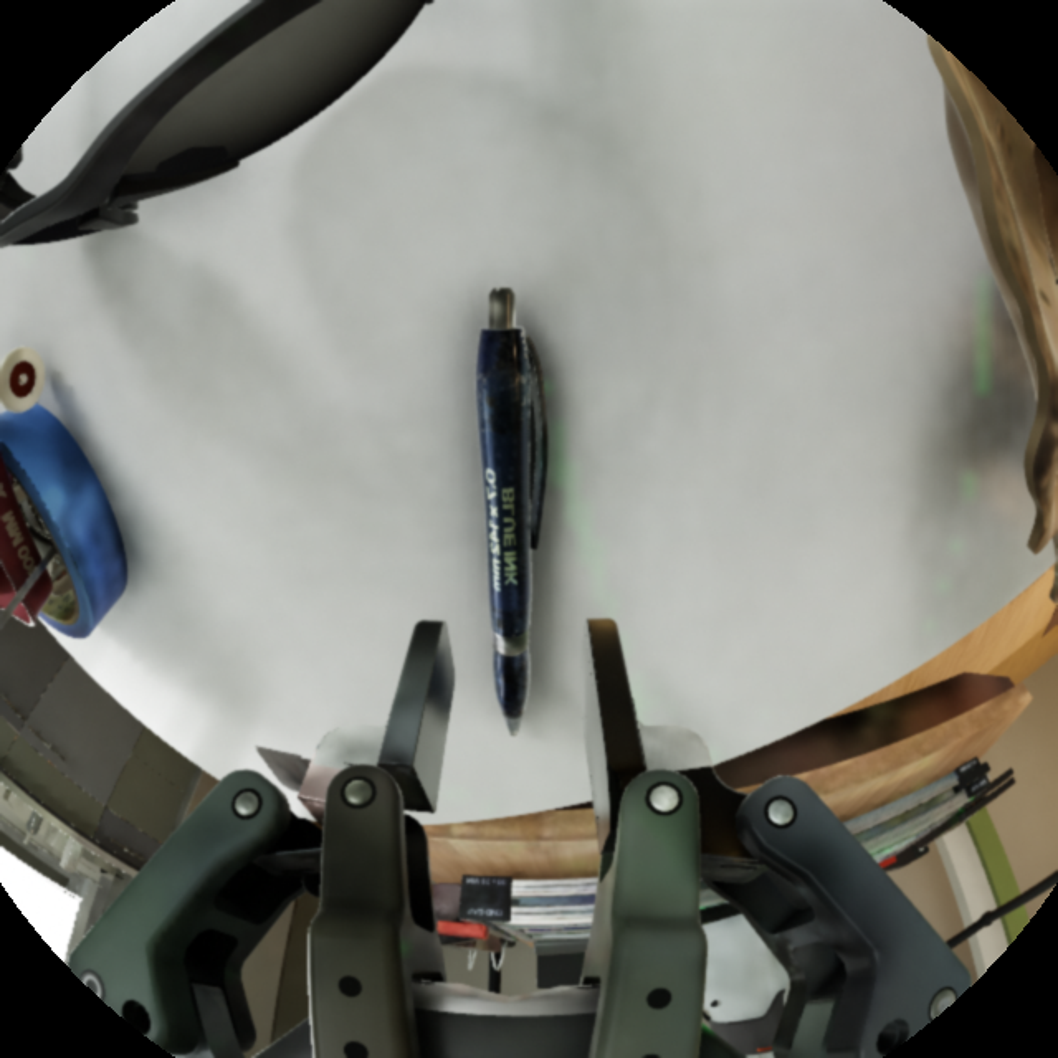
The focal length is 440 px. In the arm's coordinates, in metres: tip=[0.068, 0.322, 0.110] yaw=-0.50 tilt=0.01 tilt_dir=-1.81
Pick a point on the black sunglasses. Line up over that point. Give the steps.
Black sunglasses: at (341, 68)
Where the gripper would land: (516, 611)
Offset right in the picture ≈ -0.030 m
Offset up in the picture ≈ 0.123 m
Picture right, in the arm's axes = (cos(yaw), sin(yaw)) = (cos(-0.50), sin(-0.50)) = (0.878, -0.479)
Picture up, in the arm's axes = (-sin(yaw), cos(yaw)) = (0.479, 0.878)
Move = offset right · picture right + offset up · picture up = -0.030 · (0.878, -0.479) + 0.123 · (0.479, 0.878) = (0.033, 0.122) m
New position = tip + move = (0.068, 0.322) + (0.033, 0.122) = (0.101, 0.444) m
Distance to move = √(0.033² + 0.122²) = 0.126 m
Lined up before the move (within 0.02 m)? 0.126 ≥ 0.02, so no
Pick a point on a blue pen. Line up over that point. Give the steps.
Blue pen: at (511, 592)
Where the gripper would land: (516, 611)
Offset right in the picture ≈ 0.000 m
Offset up in the picture ≈ 0.007 m
Picture right, in the arm's axes = (cos(yaw), sin(yaw)) = (cos(-0.50), sin(-0.50)) = (0.878, -0.479)
Picture up, in the arm's axes = (-sin(yaw), cos(yaw)) = (0.479, 0.878)
Move = offset right · picture right + offset up · picture up = 0.000 · (0.878, -0.479) + 0.007 · (0.479, 0.878) = (0.003, 0.006) m
New position = tip + move = (0.068, 0.322) + (0.003, 0.006) = (0.071, 0.328) m
Distance to move = √(0.003² + 0.006²) = 0.007 m
Lined up before the move (within 0.02 m)? 0.007 < 0.02, so yes
